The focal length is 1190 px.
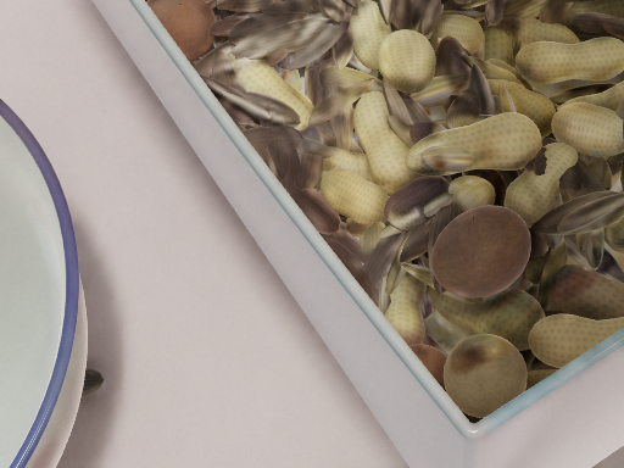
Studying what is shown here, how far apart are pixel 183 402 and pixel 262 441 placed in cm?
2.3

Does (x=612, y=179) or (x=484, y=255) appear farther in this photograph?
(x=612, y=179)

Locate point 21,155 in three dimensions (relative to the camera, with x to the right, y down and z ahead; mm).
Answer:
(-64, -17, 259)

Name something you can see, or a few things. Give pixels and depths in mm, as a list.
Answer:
- reddish-brown ball (485, 233): 261 mm
- dark purplish-brown peanut (405, 199): 276 mm

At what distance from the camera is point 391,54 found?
0.29 m

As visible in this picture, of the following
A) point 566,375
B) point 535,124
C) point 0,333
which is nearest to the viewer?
point 566,375

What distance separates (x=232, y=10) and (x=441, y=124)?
0.214 ft

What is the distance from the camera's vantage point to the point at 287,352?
30.5cm

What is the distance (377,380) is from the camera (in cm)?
23.4

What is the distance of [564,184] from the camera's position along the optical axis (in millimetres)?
274

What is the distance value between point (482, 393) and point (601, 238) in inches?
1.86

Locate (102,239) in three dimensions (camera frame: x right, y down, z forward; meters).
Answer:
(-0.057, 0.001, 0.323)

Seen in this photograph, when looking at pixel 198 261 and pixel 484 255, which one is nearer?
pixel 484 255

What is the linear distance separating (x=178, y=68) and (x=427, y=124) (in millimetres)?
88

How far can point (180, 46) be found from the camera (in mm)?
305

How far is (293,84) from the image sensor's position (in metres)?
0.31

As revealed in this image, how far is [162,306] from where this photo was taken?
1.029 ft

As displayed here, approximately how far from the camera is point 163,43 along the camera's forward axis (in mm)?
212
